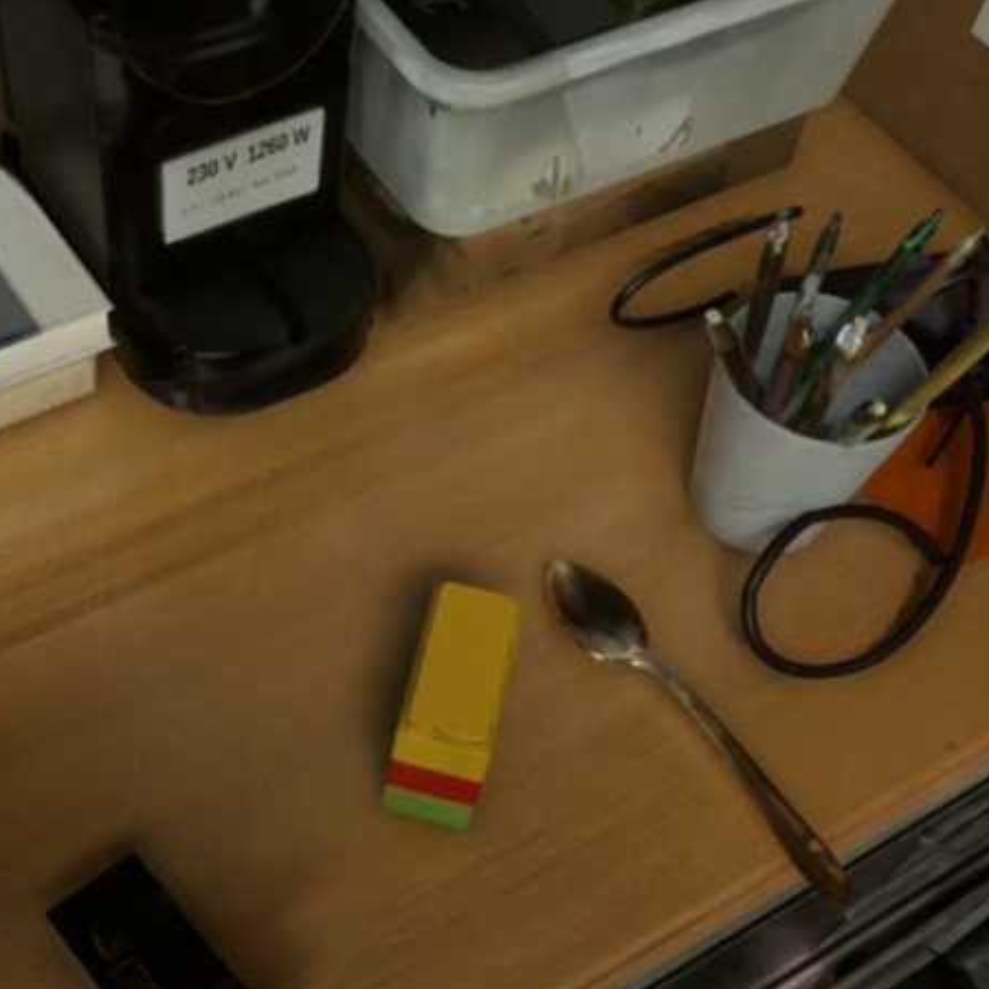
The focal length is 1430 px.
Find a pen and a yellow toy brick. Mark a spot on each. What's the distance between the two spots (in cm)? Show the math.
Pen: at (847, 341), depth ≈ 46.6 cm
Yellow toy brick: at (431, 730), depth ≈ 46.8 cm
Offset in the image plane ≈ 18.5 cm
Depth offset = 46.8 − 46.6 = 0.2 cm
Total distance = √(offset in the image plane² + depth offset²) = √(18.5² + 0.2²) = 18.5 cm
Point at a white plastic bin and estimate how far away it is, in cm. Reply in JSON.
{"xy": [585, 108], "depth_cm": 57.9}
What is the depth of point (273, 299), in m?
0.596
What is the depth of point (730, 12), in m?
0.560
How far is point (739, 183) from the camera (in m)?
0.717
